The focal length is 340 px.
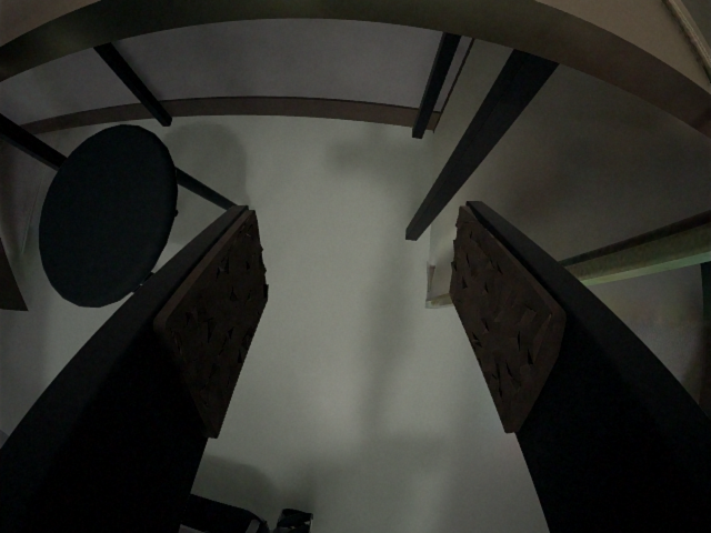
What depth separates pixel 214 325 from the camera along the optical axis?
0.05 meters

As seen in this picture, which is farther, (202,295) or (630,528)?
(202,295)

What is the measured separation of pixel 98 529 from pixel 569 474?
5.3 cm

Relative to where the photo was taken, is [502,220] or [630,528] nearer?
[630,528]

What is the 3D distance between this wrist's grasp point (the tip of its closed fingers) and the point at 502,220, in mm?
35

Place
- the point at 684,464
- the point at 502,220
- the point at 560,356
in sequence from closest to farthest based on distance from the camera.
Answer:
the point at 684,464, the point at 560,356, the point at 502,220

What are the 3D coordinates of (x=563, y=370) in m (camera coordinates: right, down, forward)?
(0.026, 0.013, 0.036)

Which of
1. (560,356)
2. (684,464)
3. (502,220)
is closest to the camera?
(684,464)

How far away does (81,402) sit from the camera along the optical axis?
23mm

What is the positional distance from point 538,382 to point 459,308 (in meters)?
0.04

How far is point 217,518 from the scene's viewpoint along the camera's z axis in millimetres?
590

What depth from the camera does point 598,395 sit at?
0.093 feet

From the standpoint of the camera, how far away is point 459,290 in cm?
7.7

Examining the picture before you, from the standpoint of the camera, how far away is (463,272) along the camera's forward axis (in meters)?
0.07

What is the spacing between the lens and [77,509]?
18mm

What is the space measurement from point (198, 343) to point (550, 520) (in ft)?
0.18

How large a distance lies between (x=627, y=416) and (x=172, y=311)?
53mm

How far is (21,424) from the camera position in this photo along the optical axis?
0.02 metres

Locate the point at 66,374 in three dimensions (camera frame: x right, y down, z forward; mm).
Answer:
(-31, 12, 26)

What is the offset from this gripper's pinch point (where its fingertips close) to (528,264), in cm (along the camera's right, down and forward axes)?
(2.6, 0.3, -3.5)

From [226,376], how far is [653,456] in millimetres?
61

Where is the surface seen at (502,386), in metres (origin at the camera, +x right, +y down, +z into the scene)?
(0.025, 0.020, 0.051)

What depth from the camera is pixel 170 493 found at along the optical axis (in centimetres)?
3.4

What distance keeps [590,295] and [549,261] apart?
0.034 ft

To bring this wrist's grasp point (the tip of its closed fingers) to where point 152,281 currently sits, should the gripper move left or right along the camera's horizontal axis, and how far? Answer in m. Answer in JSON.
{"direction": "left", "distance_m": 0.031}

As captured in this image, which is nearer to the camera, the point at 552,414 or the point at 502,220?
the point at 552,414
